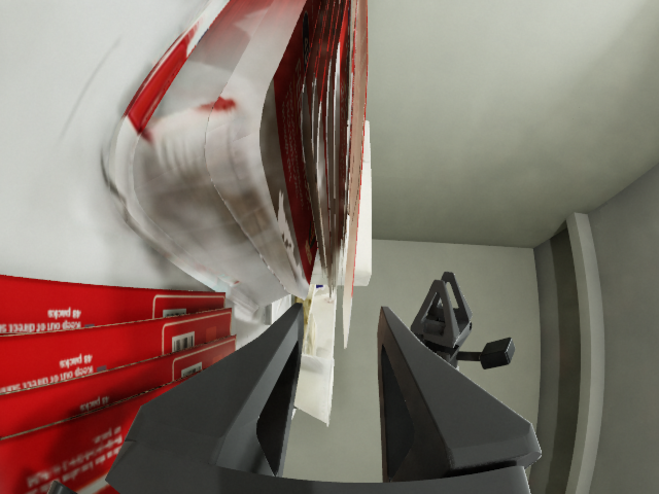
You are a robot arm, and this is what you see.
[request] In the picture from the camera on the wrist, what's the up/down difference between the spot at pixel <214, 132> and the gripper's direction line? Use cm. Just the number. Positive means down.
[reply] -6.9
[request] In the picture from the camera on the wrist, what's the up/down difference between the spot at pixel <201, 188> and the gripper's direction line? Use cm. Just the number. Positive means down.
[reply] -4.6
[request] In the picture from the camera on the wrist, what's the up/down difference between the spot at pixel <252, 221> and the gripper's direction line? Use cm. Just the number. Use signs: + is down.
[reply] -1.9
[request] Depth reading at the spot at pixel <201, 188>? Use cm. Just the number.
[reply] 11.1
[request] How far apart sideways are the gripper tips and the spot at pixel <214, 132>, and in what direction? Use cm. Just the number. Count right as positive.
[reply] -4.6
